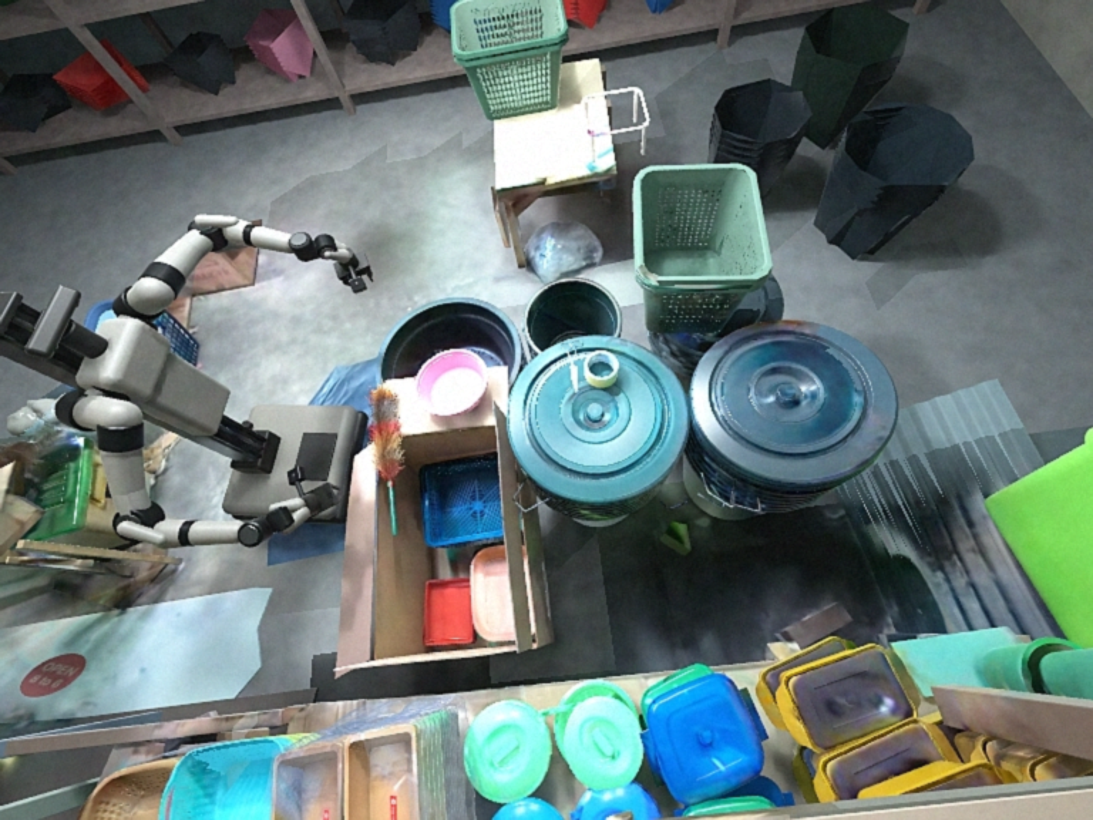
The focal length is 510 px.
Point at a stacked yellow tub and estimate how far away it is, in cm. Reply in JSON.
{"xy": [843, 772], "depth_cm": 91.5}
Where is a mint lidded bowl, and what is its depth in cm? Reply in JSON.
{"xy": [497, 748], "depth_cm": 112.8}
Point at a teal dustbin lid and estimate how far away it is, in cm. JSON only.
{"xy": [643, 439], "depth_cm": 136.2}
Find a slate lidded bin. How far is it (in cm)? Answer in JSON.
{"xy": [823, 439], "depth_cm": 125.1}
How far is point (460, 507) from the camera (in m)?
1.905
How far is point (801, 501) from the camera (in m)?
1.377
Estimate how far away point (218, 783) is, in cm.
108.0
